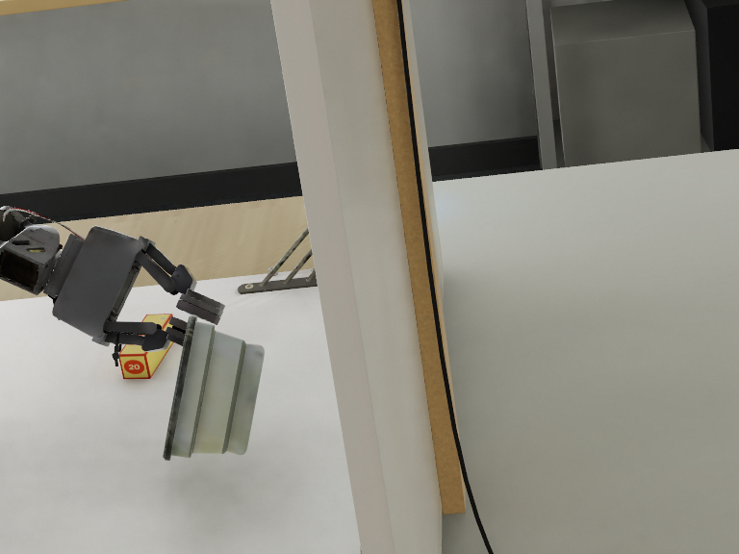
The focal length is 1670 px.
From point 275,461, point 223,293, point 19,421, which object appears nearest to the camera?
point 275,461

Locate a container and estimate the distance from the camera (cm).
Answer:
[206, 406], 124.3 cm

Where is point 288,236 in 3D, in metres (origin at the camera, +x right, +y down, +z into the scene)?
(-0.090, -0.045, 1.846)

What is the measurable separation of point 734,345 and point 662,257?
0.660 feet

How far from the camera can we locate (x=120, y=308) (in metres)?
1.346

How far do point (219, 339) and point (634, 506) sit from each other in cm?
34.4

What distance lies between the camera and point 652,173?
1.866 meters

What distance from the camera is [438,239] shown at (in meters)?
1.668

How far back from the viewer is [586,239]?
5.692 feet

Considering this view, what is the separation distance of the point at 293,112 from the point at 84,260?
0.565m

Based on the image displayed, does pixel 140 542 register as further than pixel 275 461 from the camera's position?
No

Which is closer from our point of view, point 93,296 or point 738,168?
point 93,296

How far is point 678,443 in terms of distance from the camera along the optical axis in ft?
4.455

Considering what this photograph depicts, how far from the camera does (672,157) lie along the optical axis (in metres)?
1.901

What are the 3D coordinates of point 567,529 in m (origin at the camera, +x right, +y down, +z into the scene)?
(0.150, 0.192, 1.271)

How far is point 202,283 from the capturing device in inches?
67.73

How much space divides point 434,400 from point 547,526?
0.431ft

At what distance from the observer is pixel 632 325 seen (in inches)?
61.06
